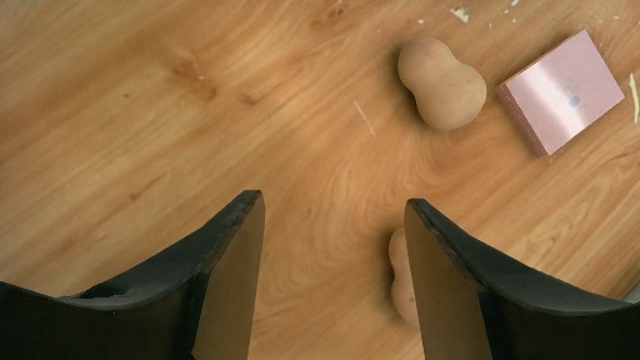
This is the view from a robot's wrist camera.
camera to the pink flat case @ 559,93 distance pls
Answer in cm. Approximately 30.5 centimetres.
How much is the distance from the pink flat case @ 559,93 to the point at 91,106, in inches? Approximately 10.5 inches.
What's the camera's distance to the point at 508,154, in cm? Approximately 30.4 centimetres.
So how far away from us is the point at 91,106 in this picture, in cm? Approximately 24.4 centimetres.
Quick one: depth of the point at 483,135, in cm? Approximately 30.1 centimetres.
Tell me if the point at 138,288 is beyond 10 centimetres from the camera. No.
